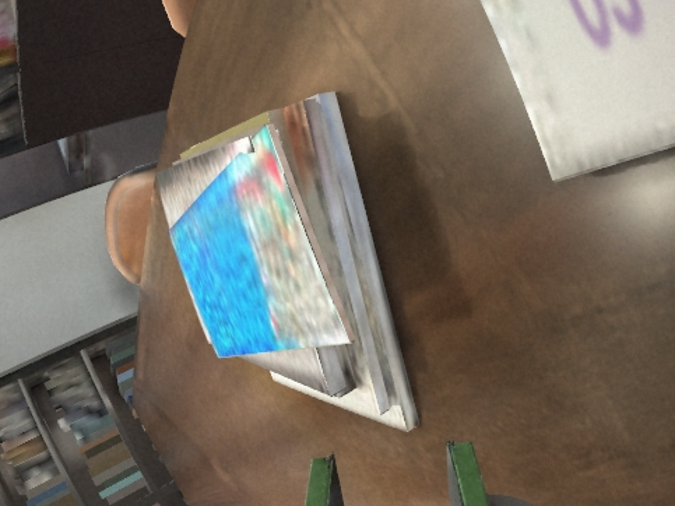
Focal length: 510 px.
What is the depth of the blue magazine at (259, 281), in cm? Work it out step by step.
Actual size ~ 14.9 cm
Opposite edges: (219, 175), (286, 350)
Apparent size = sqrt((286 - 219)**2 + (350 - 175)**2) = 187 px
Depth = focal length * actual size / apparent size = 510 * 14.9 / 187 = 40.6 cm
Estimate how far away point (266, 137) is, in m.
0.308
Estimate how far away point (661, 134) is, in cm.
19.0
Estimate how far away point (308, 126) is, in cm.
35.0
